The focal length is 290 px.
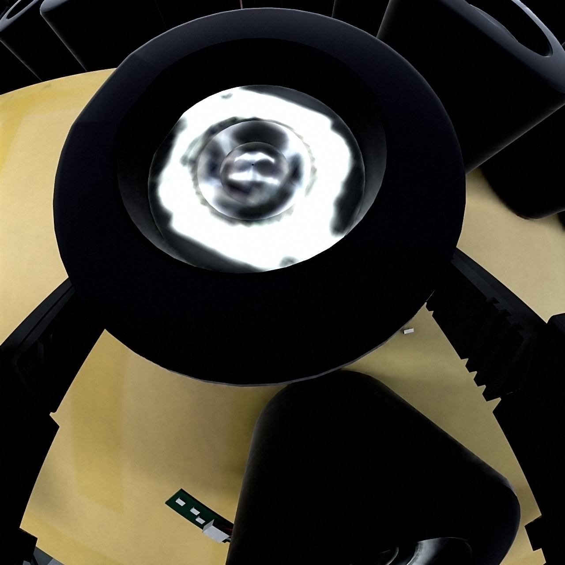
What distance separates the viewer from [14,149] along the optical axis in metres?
0.154

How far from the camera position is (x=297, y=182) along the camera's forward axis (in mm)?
60

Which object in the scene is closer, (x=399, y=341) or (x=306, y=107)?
(x=306, y=107)

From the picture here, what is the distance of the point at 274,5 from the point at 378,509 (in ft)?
1.191

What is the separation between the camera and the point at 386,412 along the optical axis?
8.2 cm

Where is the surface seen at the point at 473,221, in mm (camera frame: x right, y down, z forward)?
(122, -39, 152)

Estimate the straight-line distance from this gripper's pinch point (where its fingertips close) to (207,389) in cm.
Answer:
10.4

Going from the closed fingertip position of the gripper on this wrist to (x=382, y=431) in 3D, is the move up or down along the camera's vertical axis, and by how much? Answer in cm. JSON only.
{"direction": "down", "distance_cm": 4.2}

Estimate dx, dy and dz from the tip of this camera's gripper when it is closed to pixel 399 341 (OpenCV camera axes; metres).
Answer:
(0.068, 0.034, 0.079)

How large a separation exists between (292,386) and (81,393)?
13.6cm

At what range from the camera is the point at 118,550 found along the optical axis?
0.440ft

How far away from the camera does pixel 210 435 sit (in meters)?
0.143

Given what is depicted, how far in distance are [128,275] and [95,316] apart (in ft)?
0.036

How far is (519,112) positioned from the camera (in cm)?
6.6

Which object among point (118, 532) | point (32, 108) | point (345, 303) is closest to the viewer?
point (345, 303)

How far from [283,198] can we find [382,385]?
10.6cm

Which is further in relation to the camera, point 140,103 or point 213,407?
point 213,407

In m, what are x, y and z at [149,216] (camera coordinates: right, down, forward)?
(-0.029, -0.014, 0.057)

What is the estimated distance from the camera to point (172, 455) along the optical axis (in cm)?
14.2

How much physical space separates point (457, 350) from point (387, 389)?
0.247 ft

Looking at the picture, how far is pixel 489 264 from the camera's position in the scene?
0.151m

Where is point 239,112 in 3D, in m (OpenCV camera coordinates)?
(-0.010, -0.041, 0.061)

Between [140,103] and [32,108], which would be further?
[32,108]

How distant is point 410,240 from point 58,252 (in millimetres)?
200

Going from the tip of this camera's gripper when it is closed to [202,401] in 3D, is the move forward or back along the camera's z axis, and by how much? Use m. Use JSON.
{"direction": "forward", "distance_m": 0.076}

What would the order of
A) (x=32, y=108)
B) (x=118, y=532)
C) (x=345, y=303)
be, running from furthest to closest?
(x=32, y=108), (x=118, y=532), (x=345, y=303)

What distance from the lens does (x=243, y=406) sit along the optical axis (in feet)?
0.474
